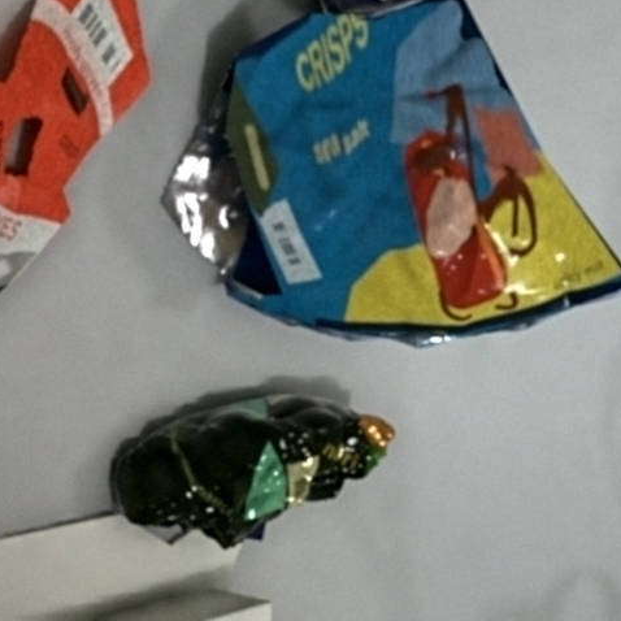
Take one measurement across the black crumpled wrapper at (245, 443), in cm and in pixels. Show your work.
Actual size ≈ 4.4 cm
Edge pixels: (226, 405), (280, 515)
Apparent size = √((280 − 226)² + (515 − 405)²) = 123 px
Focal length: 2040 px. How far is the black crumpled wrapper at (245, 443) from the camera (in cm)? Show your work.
Distance = focal length × actual size ÷ apparent size = 2040 × 4.4 ÷ 123 = 73.0 cm
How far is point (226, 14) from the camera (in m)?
0.732
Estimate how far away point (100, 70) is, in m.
0.683
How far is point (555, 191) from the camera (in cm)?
71.7
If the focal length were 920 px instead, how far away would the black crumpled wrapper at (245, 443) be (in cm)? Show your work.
Distance = focal length × actual size ÷ apparent size = 920 × 4.4 ÷ 123 = 32.9 cm
